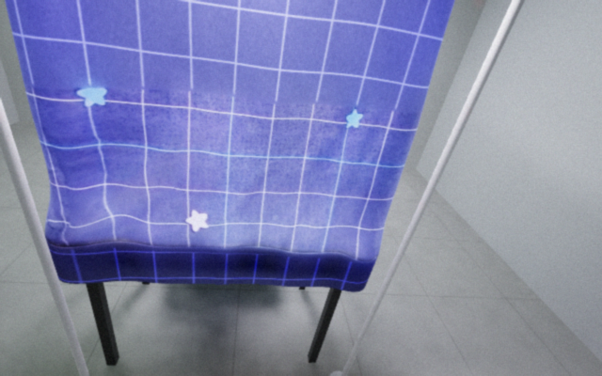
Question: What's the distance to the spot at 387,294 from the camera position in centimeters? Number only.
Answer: 186

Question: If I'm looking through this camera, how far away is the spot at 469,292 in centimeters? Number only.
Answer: 201

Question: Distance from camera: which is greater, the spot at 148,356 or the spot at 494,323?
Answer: spot at 494,323

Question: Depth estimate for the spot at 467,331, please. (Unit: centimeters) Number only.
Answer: 173

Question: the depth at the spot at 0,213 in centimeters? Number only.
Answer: 185

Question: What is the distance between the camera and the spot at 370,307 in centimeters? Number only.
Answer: 174

